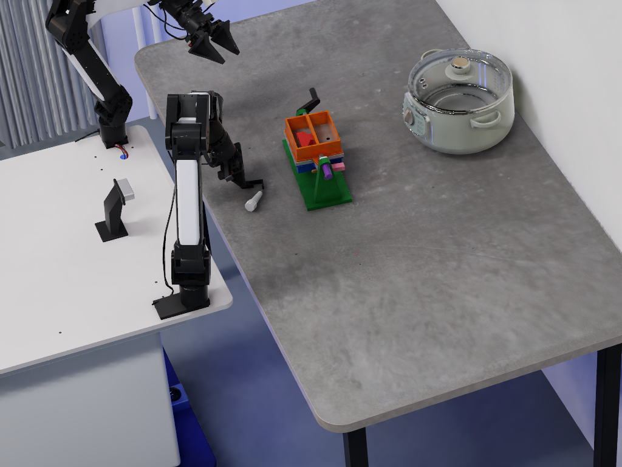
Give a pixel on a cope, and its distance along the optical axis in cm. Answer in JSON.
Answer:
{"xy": [319, 117], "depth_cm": 449.9}

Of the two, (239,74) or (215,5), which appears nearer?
(239,74)

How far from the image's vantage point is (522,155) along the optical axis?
4.52m

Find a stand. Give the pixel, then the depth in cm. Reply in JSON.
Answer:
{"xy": [314, 198], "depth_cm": 442.6}

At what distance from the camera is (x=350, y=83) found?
15.619 feet

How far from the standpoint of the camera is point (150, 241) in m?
4.38

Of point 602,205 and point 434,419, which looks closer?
point 602,205

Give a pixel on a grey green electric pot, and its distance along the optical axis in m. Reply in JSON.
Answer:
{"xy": [475, 137], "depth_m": 4.473}

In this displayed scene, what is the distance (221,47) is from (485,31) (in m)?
0.67

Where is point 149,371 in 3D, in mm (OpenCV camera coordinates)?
(-364, 310, 4444)

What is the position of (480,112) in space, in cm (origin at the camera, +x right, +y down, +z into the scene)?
(38.2, -27.2, 443.5)

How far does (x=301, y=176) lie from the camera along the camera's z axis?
14.773 feet

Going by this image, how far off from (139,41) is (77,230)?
1418mm

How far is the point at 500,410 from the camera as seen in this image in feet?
16.26

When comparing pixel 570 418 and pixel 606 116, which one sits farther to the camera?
pixel 570 418

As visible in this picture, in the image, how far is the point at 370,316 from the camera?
4.17m

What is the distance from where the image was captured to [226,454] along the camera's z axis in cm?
491.4

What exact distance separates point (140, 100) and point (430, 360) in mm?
2080

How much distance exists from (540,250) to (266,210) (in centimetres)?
62.8

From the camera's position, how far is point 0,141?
5.89 meters
